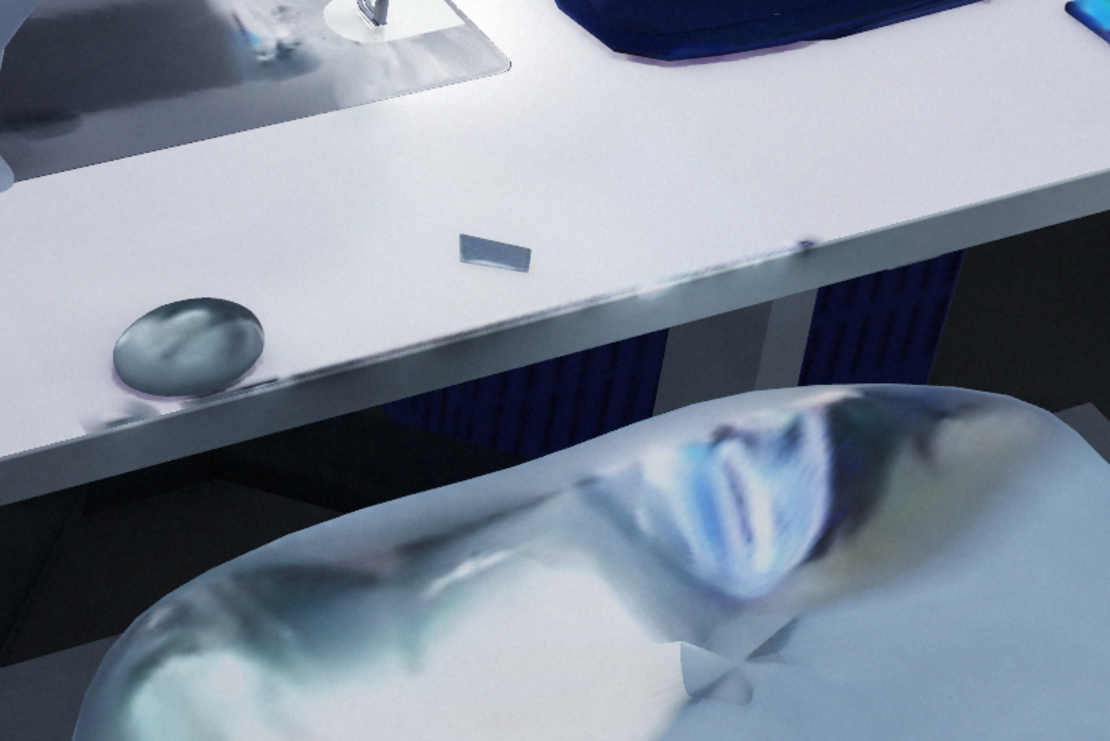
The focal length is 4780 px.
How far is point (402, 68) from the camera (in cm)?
323.5
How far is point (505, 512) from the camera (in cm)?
298.9
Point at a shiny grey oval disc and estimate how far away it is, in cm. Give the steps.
Location: (209, 348)
Edge pixels: (113, 362), (264, 332)
Size in pixels = √((264 - 113)² + (362 - 332)²) = 154 px
Actual size ≈ 9.7 cm
Depth = focal length · actual size / size in pixels = 4780 · 9.7 / 154 = 301.1 cm
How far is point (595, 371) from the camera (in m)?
3.980
